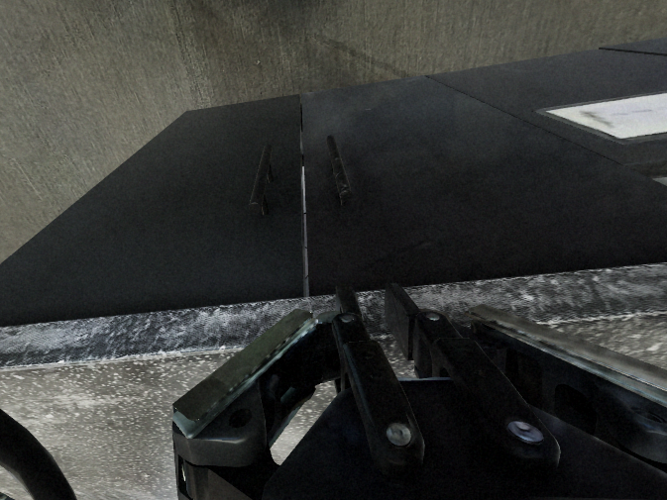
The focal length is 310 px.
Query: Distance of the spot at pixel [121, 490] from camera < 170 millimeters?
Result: No.
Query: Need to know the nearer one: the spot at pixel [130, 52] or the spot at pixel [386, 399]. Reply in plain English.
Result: The spot at pixel [386, 399] is closer.
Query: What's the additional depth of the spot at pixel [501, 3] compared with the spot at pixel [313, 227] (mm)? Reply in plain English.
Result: That's about 518 millimeters.
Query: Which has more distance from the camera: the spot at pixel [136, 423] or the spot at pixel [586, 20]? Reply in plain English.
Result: The spot at pixel [586, 20].
